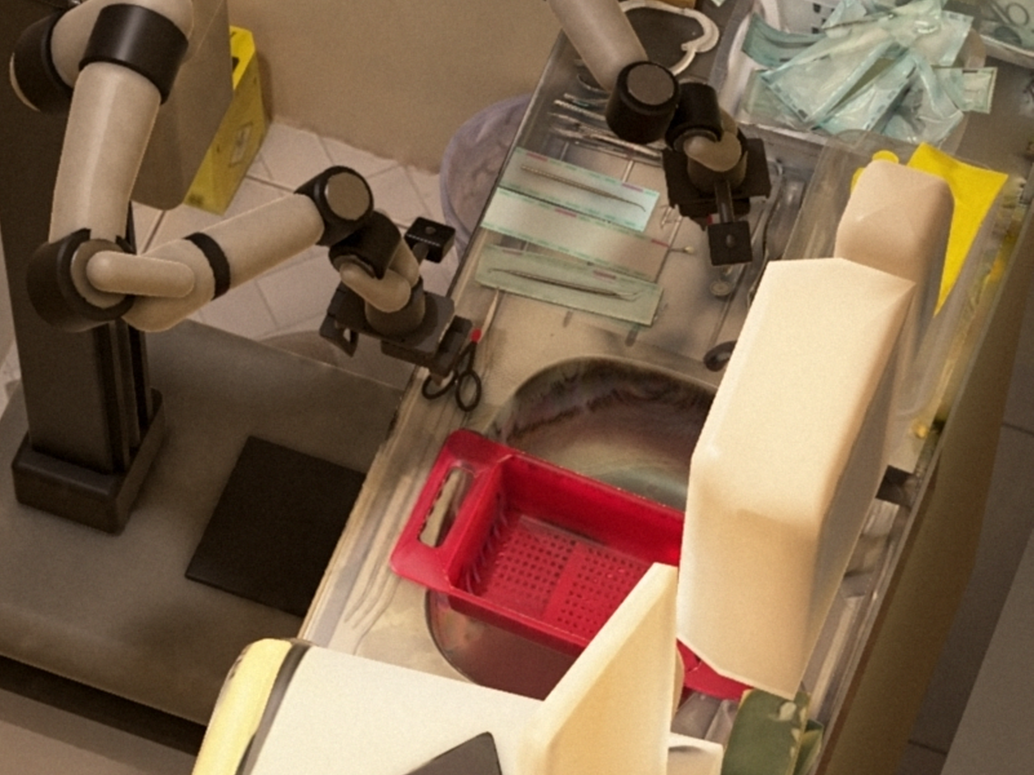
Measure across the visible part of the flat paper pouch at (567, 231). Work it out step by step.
Real size ≈ 18.4 cm
Edges: (489, 206), (660, 262)
Size in the image = sqrt((660 - 489)^2 + (262 - 206)^2) = 180 px
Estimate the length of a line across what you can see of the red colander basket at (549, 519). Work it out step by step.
Real size ≈ 17.3 cm
Edges: (510, 634), (571, 470)
Size in the image = sqrt((571 - 510)^2 + (634 - 470)^2) = 175 px
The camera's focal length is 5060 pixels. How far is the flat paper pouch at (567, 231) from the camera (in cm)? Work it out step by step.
Distance = focal length * real size / size in the image = 5060 * 18.4 / 180 = 517.2 cm
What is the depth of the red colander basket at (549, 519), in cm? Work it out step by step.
Distance = focal length * real size / size in the image = 5060 * 17.3 / 175 = 500.2 cm
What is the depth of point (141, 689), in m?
5.71
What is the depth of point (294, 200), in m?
4.71
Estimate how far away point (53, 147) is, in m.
5.14
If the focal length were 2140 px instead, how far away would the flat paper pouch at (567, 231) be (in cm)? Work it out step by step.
Distance = focal length * real size / size in the image = 2140 * 18.4 / 180 = 218.8 cm
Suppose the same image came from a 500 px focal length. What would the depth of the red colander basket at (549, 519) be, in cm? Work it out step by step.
Distance = focal length * real size / size in the image = 500 * 17.3 / 175 = 49.4 cm
